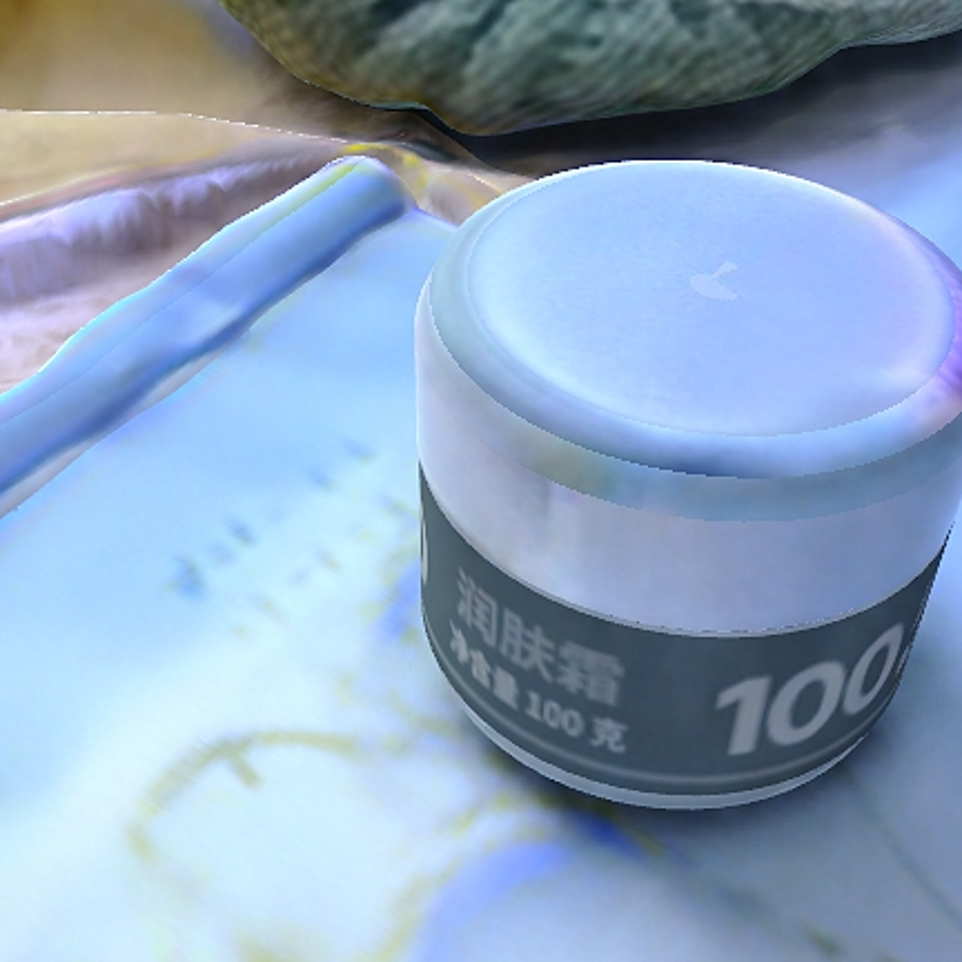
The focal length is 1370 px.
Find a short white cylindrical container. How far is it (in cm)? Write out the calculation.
Location: (493, 653)
Endpoints: (423, 619), (899, 681)
Span in the image = √((899 - 423)² + (681 - 619)²) = 480 px
Real span ≈ 5.6 cm
Depth = focal length · real span / span in the image = 1370 · 5.6 / 480 = 16.0 cm
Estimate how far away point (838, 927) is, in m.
0.152
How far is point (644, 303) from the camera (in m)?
0.144
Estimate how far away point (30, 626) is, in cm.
17.8
